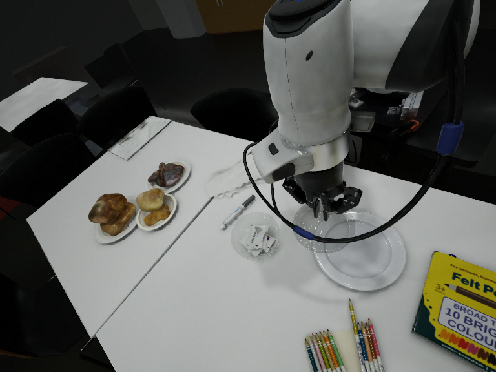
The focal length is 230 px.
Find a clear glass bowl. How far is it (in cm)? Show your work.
Position in the image: (272, 227)
Opposite edges: (231, 236), (280, 236)
Apparent span = 280 - 231 = 49 px
True span ≈ 12.6 cm
Depth = focal length · true span / apparent span = 230 · 12.6 / 49 = 59.1 cm
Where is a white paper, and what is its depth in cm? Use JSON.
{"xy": [221, 185], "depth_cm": 76.8}
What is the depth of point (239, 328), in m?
0.490
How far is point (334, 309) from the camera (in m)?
0.464
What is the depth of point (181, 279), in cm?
60.0
